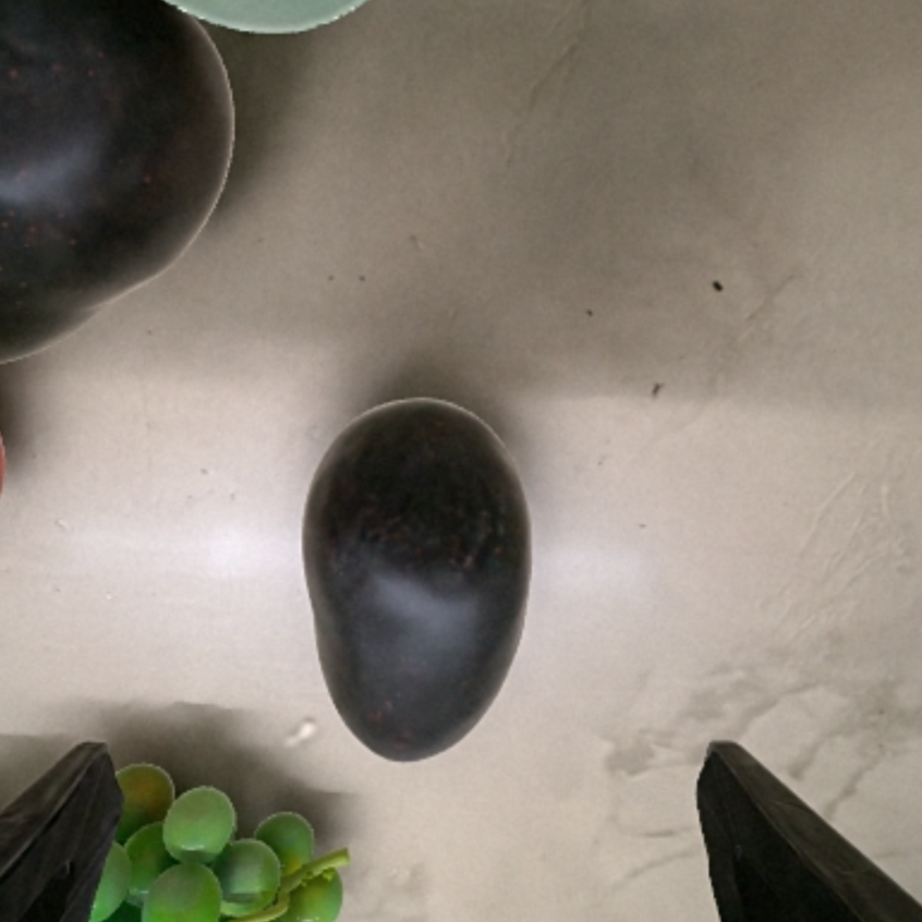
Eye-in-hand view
Query: how long is the black avocado near [386, 657] actually, not in the image
No need to be exact.
Result: 9 cm
Query: How wide is the black avocado near [386, 657], for grasping purposes? No need to be exact.
Result: 5 cm
